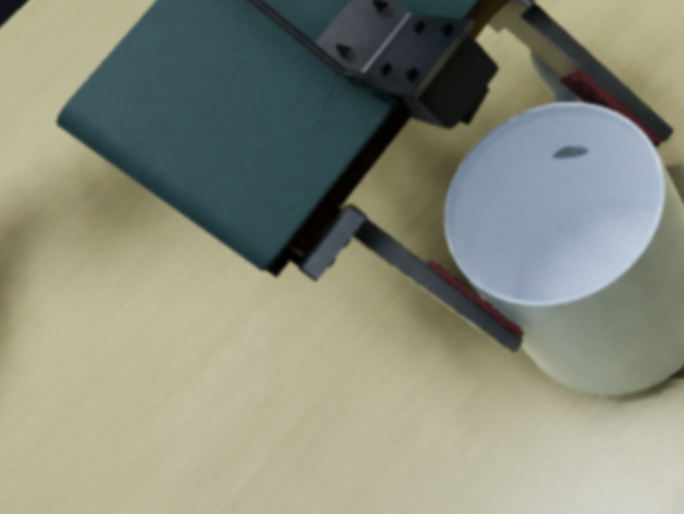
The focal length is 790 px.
The z-distance from the camera to the surface at (x=614, y=225) is 34cm.
Relative to the camera, the surface at (x=180, y=507) sits at a depth of 42cm.
Between the surface at (x=54, y=388) and the white cup seen at (x=560, y=229), the one more in the foreground is the white cup seen at (x=560, y=229).
Between the surface at (x=330, y=479) and the surface at (x=421, y=114), the one that comes first in depth is the surface at (x=421, y=114).
In the comparison between the surface at (x=6, y=488) and the surface at (x=514, y=244), the closer to the camera is the surface at (x=514, y=244).
